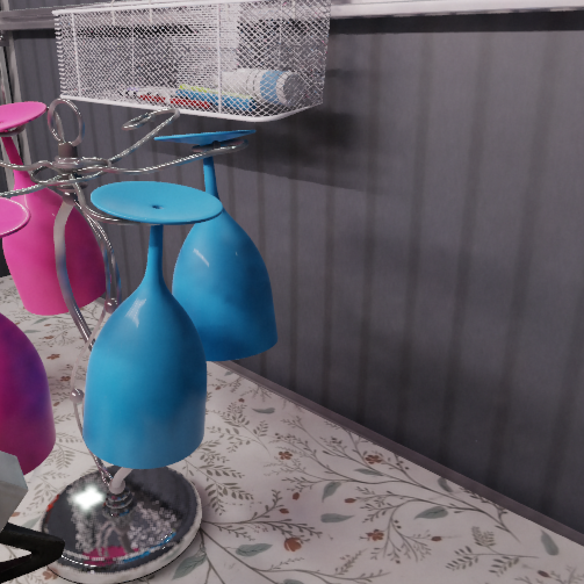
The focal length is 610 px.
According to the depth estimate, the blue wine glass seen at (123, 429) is 38 cm from the camera.
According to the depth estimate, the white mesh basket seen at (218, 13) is 55 cm from the camera.
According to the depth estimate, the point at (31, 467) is 40 cm from the camera.
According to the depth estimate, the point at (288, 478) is 62 cm from the camera.
